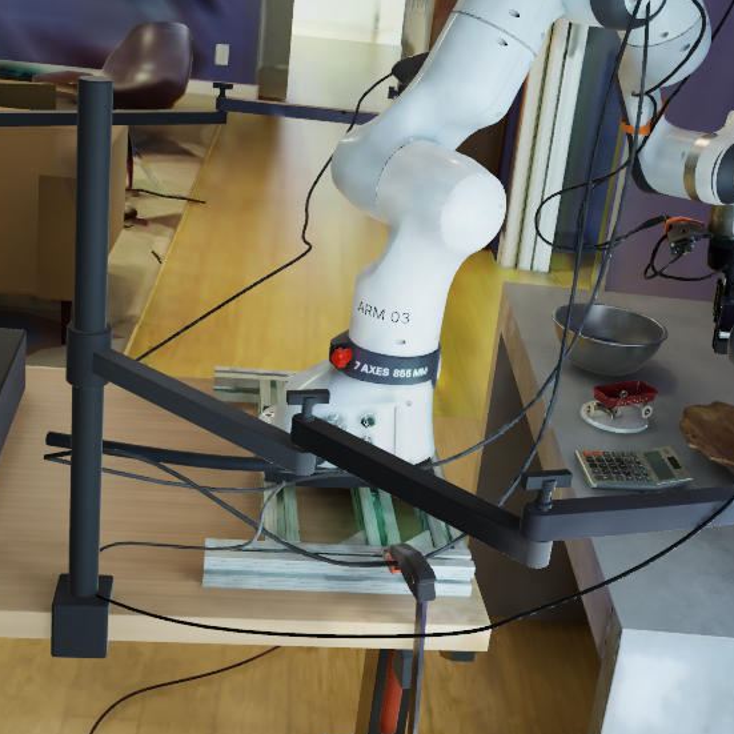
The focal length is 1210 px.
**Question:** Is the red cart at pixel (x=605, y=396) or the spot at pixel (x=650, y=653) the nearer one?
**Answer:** spot at pixel (x=650, y=653)

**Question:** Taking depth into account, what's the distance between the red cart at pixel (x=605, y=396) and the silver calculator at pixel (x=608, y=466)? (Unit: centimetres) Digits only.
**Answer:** 17

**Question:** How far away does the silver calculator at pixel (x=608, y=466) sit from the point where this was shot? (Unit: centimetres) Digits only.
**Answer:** 169

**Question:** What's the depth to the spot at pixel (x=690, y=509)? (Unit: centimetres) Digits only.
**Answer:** 88

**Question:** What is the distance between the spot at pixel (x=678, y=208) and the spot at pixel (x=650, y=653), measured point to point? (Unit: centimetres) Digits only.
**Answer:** 159

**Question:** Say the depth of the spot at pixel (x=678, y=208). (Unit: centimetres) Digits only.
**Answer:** 275

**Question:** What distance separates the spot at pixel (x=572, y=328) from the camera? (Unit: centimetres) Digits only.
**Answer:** 213

